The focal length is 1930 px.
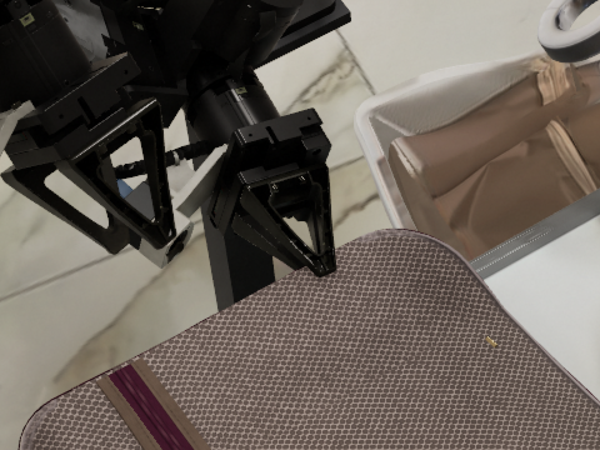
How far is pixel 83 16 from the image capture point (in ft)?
4.118

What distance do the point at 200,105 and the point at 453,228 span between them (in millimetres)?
367

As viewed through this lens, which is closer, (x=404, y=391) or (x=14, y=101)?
(x=14, y=101)

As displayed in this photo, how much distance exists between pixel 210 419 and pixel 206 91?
24.4 cm

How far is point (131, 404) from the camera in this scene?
3.906 ft

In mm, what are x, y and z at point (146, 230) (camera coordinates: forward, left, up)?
(1042, 83, -3)

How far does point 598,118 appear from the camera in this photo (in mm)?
1589

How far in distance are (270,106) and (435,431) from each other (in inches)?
10.19

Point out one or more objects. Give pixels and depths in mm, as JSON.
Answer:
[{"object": "white plastic bin", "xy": [416, 113], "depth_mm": 1654}]

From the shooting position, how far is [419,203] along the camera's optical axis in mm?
1623

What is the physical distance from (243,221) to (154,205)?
0.840 ft

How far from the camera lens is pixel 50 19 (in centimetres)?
102.4

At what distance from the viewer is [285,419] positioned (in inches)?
47.57

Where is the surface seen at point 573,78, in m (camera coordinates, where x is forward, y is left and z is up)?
(1.635, -0.232, 0.125)

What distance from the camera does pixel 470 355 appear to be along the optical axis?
1263 millimetres

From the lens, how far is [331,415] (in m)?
1.215

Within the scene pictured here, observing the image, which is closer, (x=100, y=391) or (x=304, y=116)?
(x=100, y=391)
